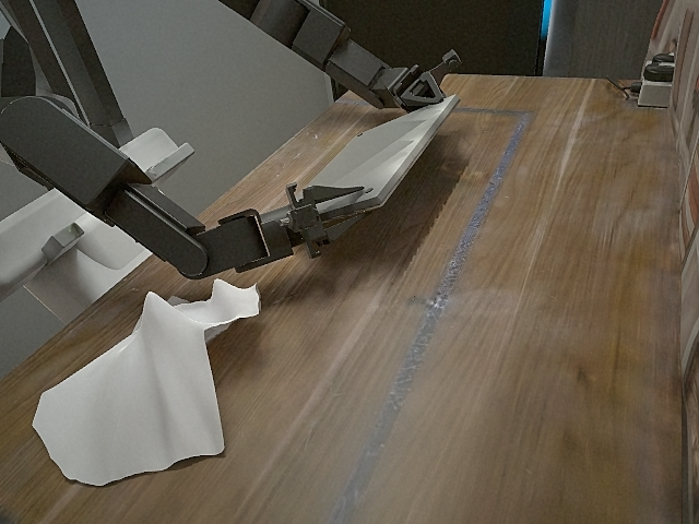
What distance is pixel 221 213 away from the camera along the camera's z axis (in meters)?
0.899

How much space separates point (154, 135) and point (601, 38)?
1.902 m

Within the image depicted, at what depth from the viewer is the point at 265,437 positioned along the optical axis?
20.74 inches

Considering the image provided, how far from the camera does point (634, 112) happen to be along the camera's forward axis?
100.1 centimetres

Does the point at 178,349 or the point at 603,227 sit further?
the point at 603,227

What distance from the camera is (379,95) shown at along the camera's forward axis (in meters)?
1.073

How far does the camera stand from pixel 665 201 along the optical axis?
759 mm

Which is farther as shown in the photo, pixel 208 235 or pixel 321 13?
pixel 321 13

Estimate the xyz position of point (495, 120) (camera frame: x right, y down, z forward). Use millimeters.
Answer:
(303, -294, 1055)

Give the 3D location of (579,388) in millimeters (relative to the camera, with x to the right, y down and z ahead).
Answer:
(238, 131, 525)

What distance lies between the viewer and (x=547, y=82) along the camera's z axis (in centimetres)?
118.0

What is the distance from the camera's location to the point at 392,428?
0.516 m

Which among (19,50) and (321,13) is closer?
(19,50)

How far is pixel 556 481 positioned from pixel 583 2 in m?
2.205

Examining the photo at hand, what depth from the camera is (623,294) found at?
0.621 m

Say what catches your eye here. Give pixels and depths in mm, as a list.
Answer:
- white cloth (125, 389): 543 mm

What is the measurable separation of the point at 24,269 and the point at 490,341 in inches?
32.34

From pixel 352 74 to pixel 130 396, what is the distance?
31.06 inches
